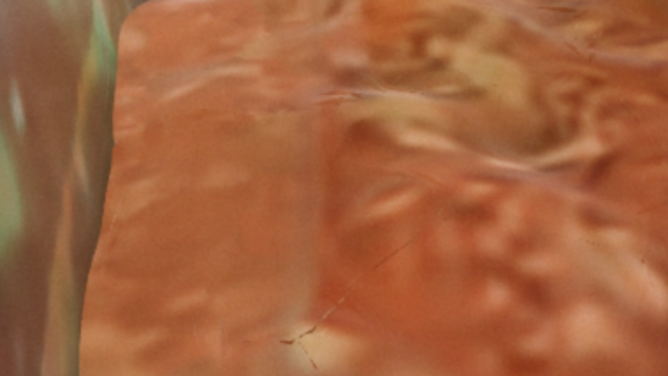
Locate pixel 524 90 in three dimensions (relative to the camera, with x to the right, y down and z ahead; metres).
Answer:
(0.030, -0.015, 0.175)

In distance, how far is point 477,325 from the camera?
0.449ft

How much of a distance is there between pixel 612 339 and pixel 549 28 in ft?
0.241

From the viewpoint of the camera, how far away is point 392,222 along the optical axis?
14.1 cm

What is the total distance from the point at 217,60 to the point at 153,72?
10mm

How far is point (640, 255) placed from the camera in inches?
5.74

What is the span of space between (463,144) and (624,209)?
0.081ft

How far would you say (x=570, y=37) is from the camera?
0.193 m

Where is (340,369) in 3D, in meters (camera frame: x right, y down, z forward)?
(0.001, 0.019, 0.120)

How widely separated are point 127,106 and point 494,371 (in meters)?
0.070

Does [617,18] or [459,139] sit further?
[617,18]

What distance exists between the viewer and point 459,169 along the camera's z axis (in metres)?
0.153

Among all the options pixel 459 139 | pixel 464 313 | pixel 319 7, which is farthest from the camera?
pixel 319 7

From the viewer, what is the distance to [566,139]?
6.73 inches

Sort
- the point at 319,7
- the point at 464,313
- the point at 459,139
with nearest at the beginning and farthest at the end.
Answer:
the point at 464,313, the point at 459,139, the point at 319,7

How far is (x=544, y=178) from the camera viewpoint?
160mm

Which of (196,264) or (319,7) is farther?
(319,7)

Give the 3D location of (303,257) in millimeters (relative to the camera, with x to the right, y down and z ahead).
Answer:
(-4, 8, 139)

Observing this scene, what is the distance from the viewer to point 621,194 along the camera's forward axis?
0.157m

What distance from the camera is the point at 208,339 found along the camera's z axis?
12.8 centimetres

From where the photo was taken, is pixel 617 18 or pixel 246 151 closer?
pixel 246 151

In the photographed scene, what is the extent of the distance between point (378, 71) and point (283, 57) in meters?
0.015
